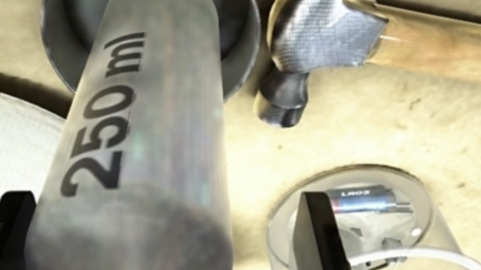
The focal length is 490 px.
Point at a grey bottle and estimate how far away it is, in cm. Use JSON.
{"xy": [149, 232], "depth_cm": 10.3}
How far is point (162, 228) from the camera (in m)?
0.10
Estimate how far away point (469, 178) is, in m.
0.29
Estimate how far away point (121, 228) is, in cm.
10.2
